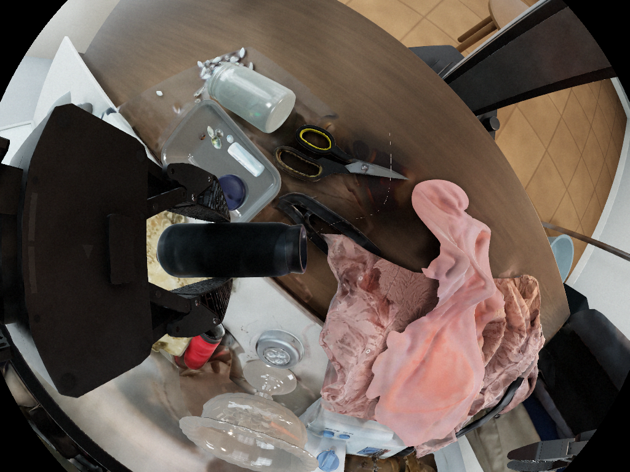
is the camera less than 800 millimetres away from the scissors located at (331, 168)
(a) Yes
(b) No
a
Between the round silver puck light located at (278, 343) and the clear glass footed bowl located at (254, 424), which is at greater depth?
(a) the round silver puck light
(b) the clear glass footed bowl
a
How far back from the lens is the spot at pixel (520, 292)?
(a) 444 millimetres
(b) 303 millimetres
b
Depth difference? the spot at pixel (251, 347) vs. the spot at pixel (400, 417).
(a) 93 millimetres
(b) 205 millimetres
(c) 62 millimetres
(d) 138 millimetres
a
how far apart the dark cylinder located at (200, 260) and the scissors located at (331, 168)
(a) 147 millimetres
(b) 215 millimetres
b
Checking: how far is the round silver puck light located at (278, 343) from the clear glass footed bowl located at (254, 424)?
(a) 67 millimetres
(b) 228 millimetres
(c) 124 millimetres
c
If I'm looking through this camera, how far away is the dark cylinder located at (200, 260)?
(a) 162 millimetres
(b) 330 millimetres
a
